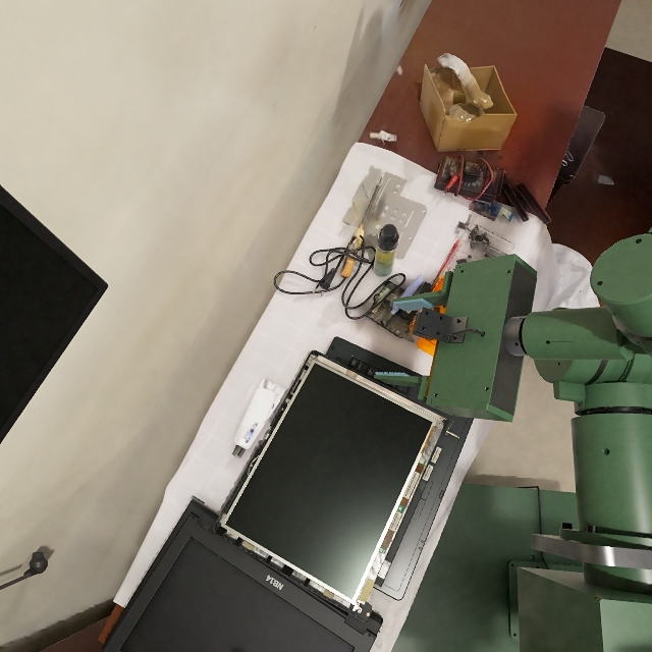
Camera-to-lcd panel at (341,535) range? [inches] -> 30.2
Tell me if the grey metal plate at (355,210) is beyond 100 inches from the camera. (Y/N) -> N.
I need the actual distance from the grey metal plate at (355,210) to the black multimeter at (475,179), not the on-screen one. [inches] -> 9.4
